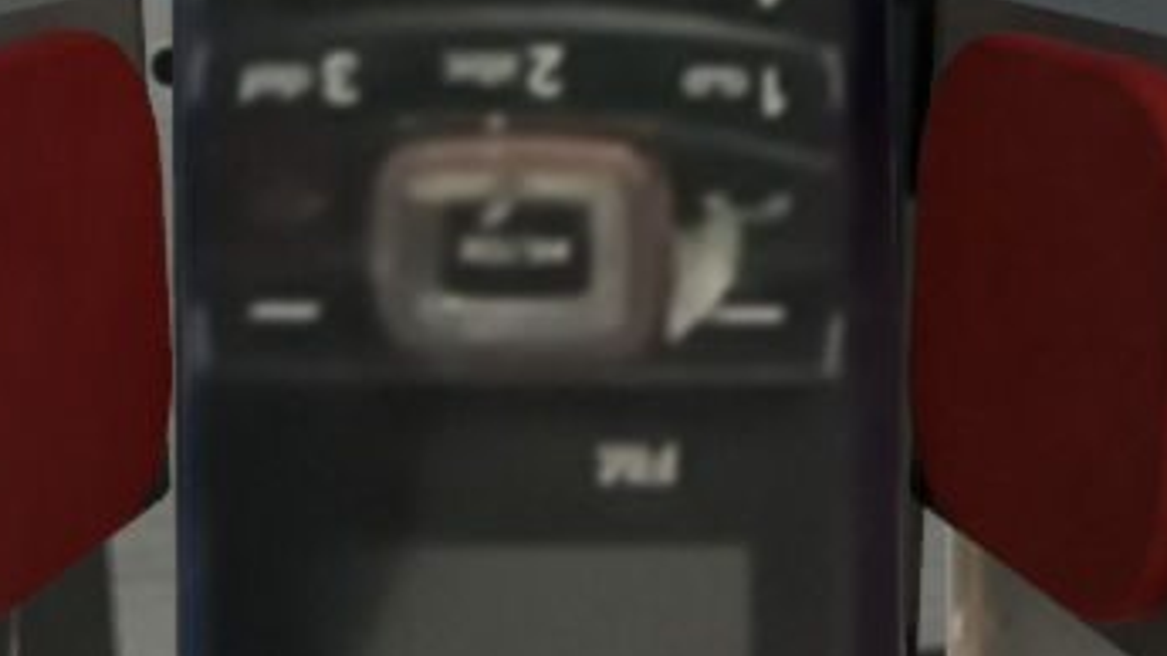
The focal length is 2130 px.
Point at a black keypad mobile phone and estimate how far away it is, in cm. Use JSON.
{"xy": [657, 650], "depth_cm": 14.2}
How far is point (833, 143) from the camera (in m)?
0.141
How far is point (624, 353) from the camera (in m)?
0.141
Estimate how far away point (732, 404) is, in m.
0.141
